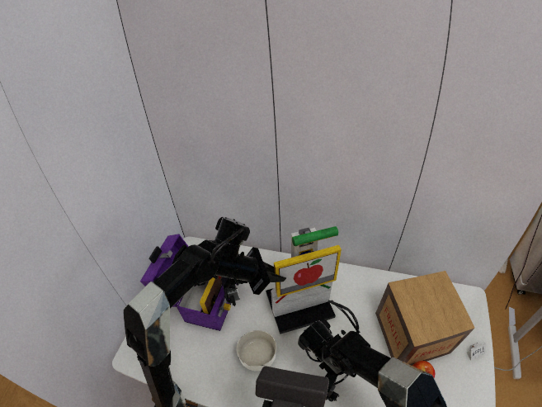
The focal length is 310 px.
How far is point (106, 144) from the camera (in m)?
0.73
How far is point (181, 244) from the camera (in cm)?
97.8
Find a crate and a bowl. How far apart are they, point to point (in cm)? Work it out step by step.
Crate: at (411, 331), depth ≈ 68.9 cm
Bowl: at (261, 355), depth ≈ 86.6 cm
Offset across the image ≈ 38.1 cm
Depth offset = 86.6 − 68.9 = 17.7 cm
Distance = √(offset across the image² + depth offset²) = √(38.1² + 17.7²) = 42.0 cm
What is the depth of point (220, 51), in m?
0.66
